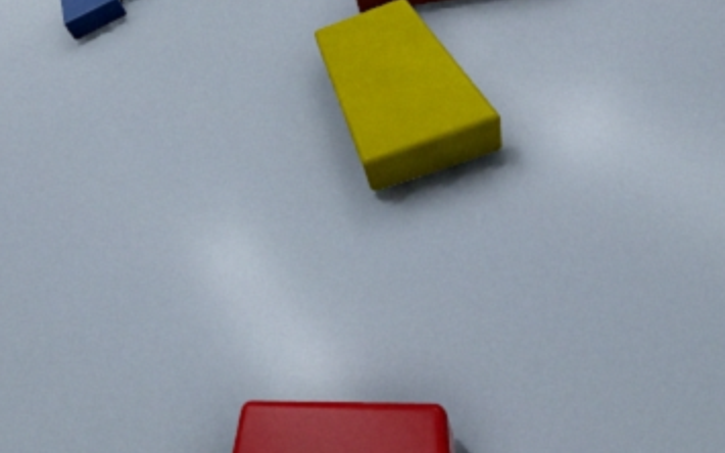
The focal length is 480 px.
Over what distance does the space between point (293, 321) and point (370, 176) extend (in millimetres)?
22

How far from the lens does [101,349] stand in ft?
0.21

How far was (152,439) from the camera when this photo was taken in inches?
2.21

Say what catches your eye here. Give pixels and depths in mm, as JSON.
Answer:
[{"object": "yellow domino", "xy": [427, 125], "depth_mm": 68}, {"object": "dark blue domino", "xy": [92, 9], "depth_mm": 140}]

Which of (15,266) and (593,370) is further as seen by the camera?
(15,266)

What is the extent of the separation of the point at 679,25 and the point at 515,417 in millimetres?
68

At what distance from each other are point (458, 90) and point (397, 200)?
1.9 centimetres

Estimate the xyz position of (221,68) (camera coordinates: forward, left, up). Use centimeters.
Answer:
(10.8, 3.4, 3.8)

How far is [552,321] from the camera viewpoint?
0.182ft

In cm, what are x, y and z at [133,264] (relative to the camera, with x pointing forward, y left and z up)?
(7.4, 3.7, -0.6)

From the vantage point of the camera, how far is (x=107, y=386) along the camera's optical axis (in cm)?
6.1

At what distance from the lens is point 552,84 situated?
78mm

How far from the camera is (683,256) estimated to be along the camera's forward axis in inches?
2.24

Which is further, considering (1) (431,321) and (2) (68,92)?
(2) (68,92)

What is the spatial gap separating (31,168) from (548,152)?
0.345 ft

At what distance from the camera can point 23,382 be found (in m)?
0.07

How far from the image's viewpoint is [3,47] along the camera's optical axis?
0.16 meters

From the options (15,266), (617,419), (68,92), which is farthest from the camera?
(68,92)
